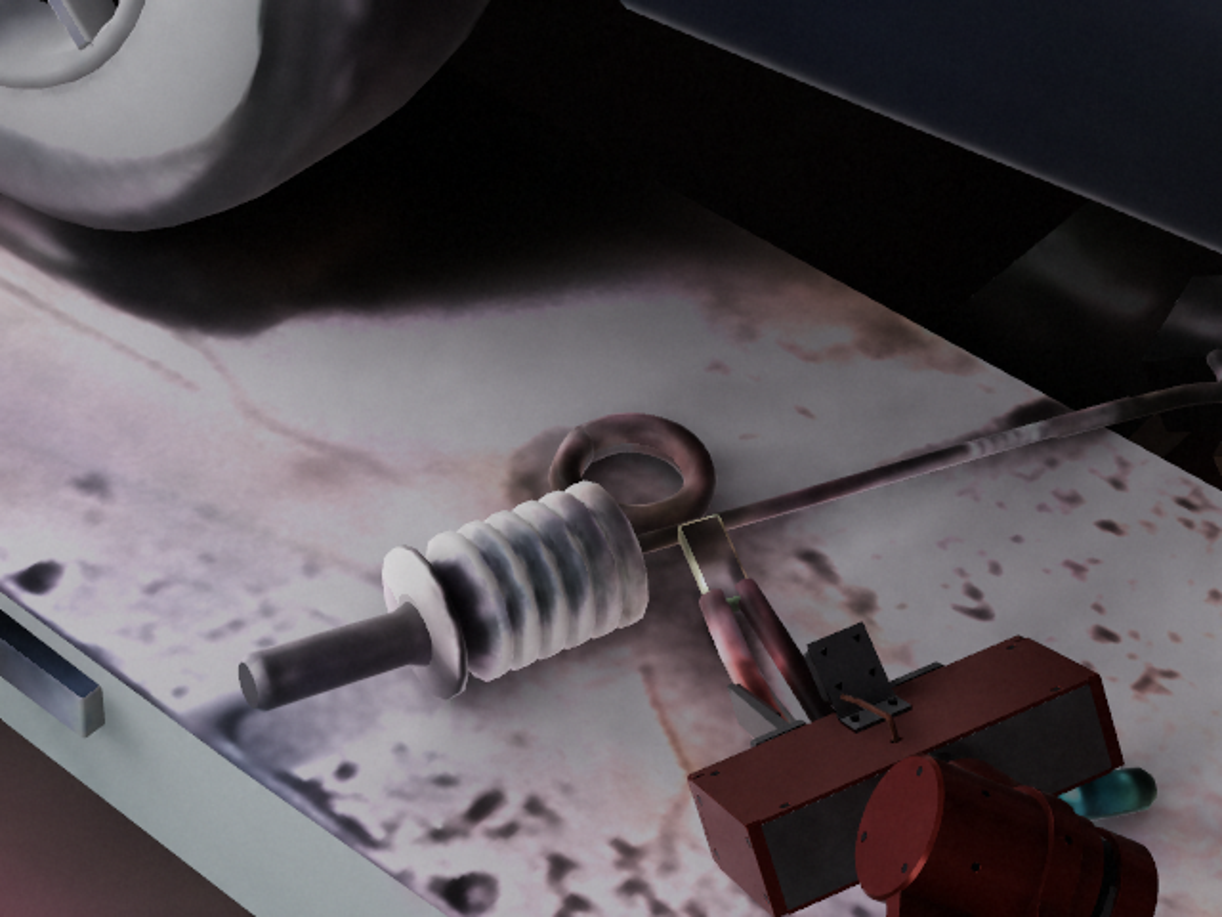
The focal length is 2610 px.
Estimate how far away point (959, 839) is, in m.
0.886
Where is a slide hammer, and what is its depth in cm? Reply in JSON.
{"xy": [506, 587], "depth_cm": 125.0}
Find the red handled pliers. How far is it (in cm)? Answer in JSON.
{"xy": [709, 537], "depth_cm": 128.1}
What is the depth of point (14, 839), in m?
1.864
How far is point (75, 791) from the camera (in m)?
1.899
